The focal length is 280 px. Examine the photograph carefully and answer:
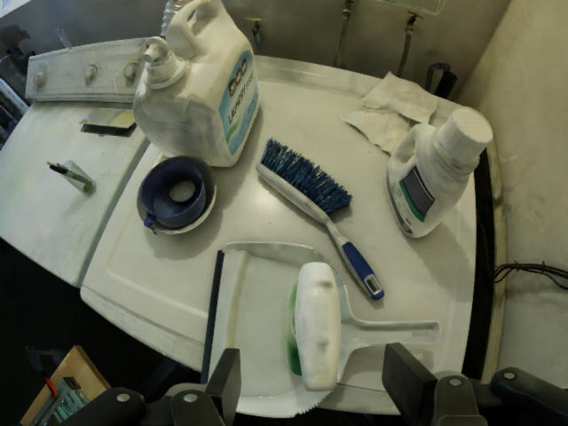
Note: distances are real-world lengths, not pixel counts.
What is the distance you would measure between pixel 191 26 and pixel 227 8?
1.809 feet

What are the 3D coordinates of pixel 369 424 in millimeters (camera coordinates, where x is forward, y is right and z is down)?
(1107, 435, 1076)

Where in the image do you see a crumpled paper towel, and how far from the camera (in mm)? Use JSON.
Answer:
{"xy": [390, 107], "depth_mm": 559}

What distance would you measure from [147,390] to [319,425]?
2.880 ft

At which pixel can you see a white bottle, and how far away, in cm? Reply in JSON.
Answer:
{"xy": [424, 195], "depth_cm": 35.9}

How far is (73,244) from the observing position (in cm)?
53.4

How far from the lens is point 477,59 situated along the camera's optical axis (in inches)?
26.79

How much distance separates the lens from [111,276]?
1.389 feet

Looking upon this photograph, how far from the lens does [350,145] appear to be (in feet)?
1.731

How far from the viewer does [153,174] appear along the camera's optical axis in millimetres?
437

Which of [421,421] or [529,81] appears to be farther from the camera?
[529,81]

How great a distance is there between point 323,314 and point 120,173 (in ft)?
2.107

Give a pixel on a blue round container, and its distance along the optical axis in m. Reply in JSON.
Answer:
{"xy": [154, 184], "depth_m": 0.450}

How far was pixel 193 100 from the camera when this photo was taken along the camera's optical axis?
1.160 feet

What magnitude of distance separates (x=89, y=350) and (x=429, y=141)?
6.107 ft

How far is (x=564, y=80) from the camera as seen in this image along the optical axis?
306 millimetres

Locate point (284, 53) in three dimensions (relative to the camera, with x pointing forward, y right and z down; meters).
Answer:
(0.912, 0.002, -0.578)

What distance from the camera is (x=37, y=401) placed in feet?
1.447

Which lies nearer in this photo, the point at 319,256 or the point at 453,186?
the point at 453,186

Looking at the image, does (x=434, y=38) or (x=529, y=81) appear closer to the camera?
(x=529, y=81)
